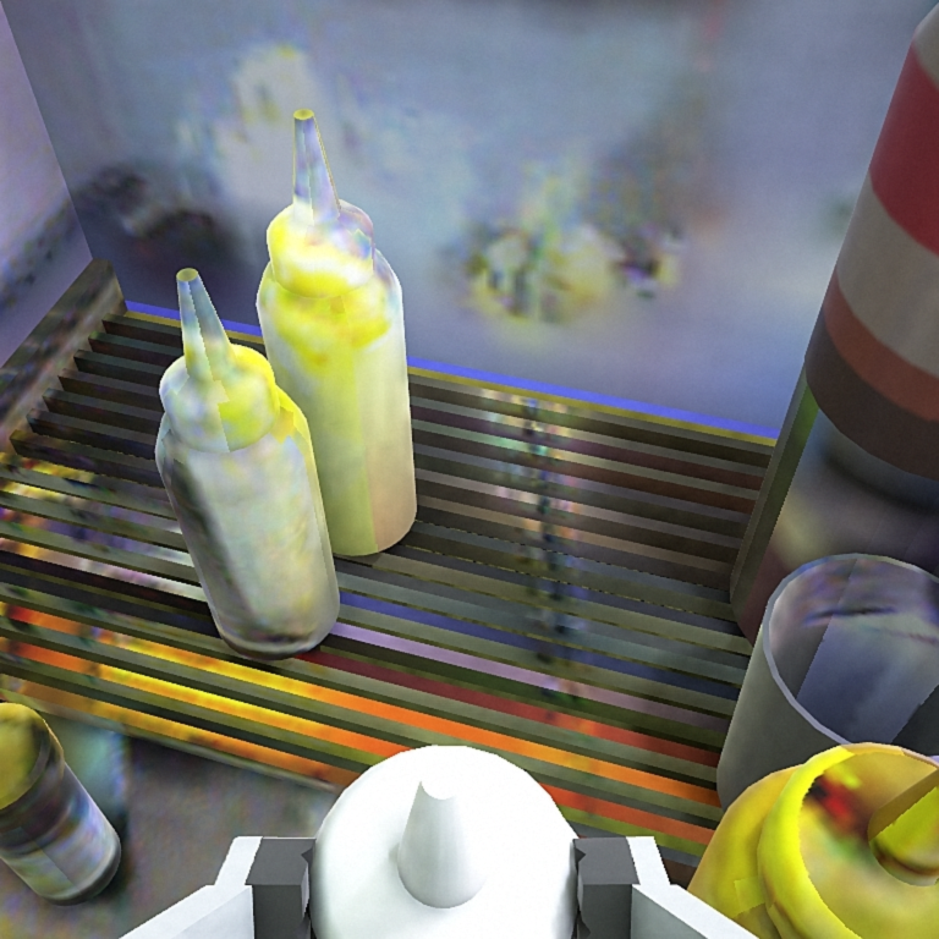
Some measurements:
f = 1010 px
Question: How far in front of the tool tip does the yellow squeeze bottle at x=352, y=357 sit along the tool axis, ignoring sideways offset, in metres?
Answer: 0.182 metres.

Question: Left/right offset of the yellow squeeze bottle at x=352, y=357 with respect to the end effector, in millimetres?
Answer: Left 36 millimetres.

